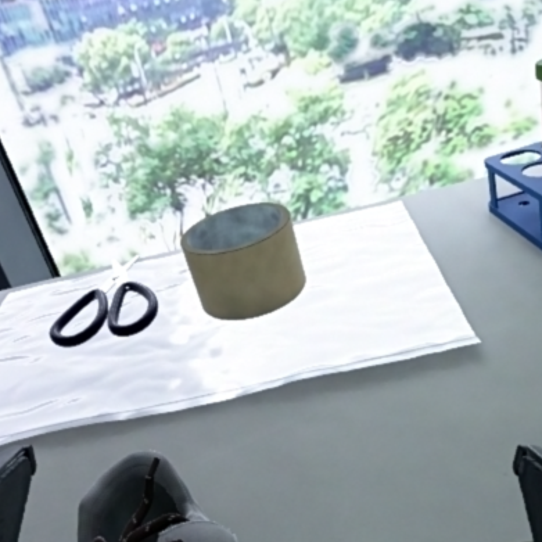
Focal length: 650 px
The plastic bag at (178, 361) has a depth from the camera of 462mm.
The black scissors at (110, 283) has a depth from the camera of 599mm.
The spot at pixel (223, 239) has a depth from the camera of 539mm.
The blue tube rack at (537, 223) has a depth from the camera of 502mm.
The spot at pixel (173, 440) has a depth from the camera of 389mm.
